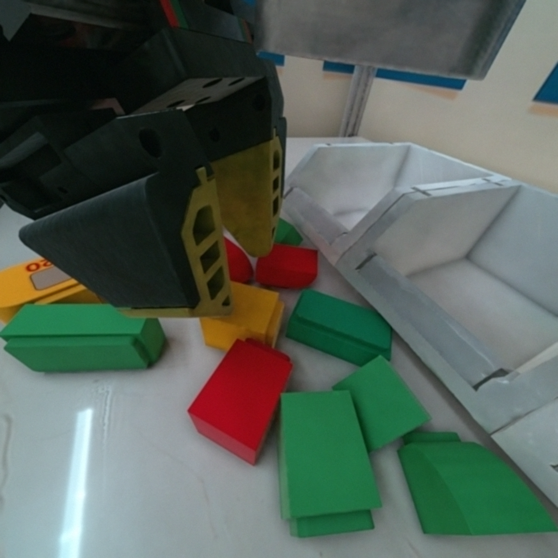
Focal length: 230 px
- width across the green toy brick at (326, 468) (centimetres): 3.9
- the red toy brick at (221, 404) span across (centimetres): 3.3
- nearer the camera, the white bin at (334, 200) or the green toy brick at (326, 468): green toy brick
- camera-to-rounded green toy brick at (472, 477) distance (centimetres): 9.0
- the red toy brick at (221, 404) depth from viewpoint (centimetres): 9.7
